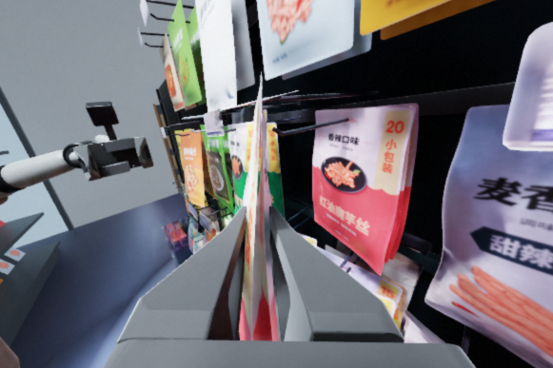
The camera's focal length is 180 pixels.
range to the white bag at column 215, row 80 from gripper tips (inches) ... 12
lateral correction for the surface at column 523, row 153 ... right
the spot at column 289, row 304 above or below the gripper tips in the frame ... below
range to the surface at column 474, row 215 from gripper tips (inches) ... 9
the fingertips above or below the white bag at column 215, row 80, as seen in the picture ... below
